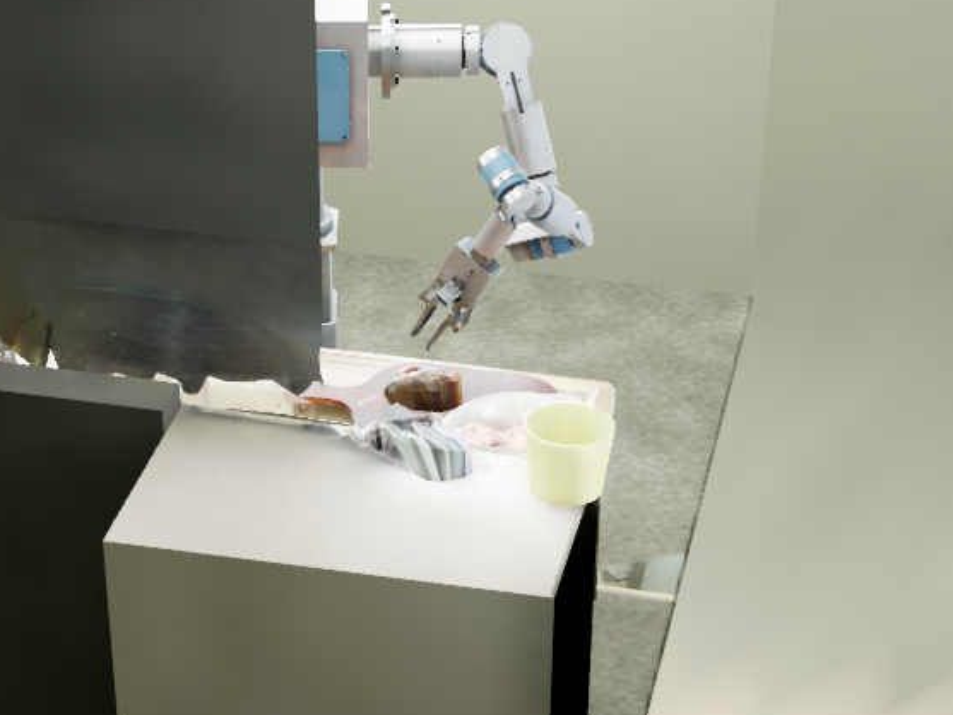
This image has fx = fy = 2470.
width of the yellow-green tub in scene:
0.12m
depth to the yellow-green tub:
3.66m
